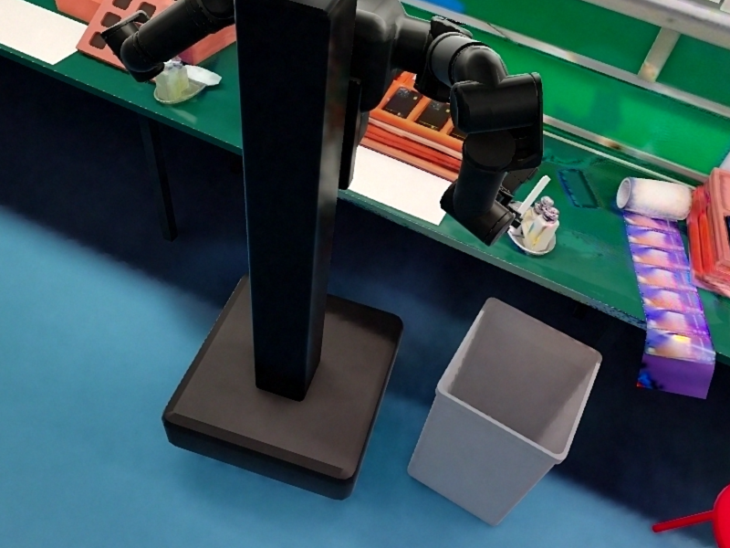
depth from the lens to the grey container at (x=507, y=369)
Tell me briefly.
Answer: It's roughly 1.85 m from the lens.
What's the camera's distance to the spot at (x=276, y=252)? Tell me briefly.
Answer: 1.27 m.
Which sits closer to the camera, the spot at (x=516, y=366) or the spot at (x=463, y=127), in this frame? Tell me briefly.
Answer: The spot at (x=463, y=127) is nearer.
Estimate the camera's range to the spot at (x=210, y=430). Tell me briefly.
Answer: I'd say 1.67 m.
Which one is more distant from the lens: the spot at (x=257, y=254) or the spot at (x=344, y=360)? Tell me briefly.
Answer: The spot at (x=344, y=360) lies farther out.
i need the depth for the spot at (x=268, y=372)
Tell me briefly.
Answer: About 1.67 m.
